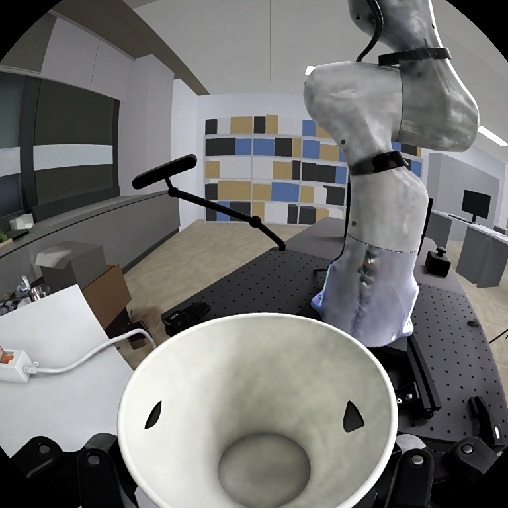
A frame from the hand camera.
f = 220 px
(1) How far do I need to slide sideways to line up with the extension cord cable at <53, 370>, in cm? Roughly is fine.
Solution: left by 34 cm
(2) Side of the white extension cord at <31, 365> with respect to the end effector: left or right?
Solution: left
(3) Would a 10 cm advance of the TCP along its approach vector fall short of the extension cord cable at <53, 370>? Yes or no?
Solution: yes
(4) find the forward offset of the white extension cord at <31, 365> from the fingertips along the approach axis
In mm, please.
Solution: 124 mm
